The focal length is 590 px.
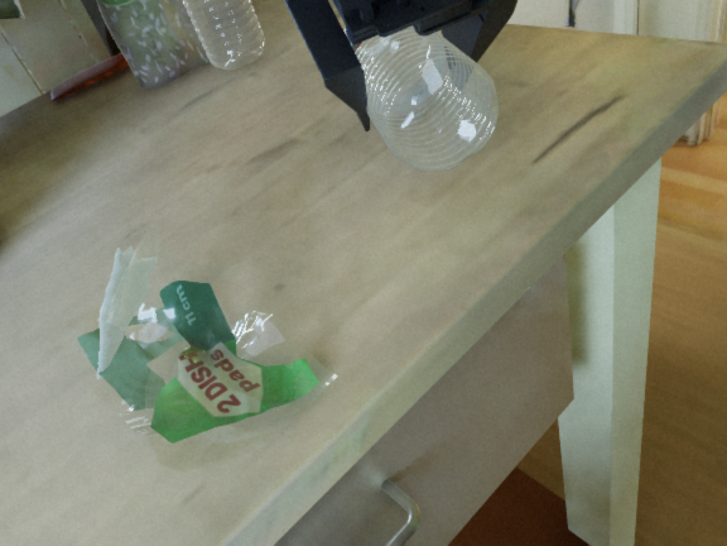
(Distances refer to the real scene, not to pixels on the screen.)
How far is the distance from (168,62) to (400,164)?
0.34 metres

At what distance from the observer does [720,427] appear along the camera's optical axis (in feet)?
3.63

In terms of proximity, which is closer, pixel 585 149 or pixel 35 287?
pixel 585 149

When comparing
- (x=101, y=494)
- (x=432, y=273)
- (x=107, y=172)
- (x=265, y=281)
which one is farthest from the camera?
(x=107, y=172)

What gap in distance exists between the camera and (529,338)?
38.4 centimetres

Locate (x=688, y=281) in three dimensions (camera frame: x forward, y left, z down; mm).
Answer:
(1372, -743, 19)

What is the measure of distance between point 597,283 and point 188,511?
340mm

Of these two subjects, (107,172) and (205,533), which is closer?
(205,533)

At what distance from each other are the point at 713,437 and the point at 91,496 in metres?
1.15

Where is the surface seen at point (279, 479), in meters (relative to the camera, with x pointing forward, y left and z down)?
(0.233, 0.033, 0.081)

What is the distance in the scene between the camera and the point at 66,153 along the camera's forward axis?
543mm

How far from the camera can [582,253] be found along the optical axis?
0.44 meters

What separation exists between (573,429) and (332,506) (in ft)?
1.29

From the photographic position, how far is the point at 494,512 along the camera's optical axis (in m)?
0.84

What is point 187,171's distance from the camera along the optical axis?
450 millimetres

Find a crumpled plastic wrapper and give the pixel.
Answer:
[171,359]

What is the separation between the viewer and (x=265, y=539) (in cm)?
23.5

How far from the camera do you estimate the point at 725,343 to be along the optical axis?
4.041ft
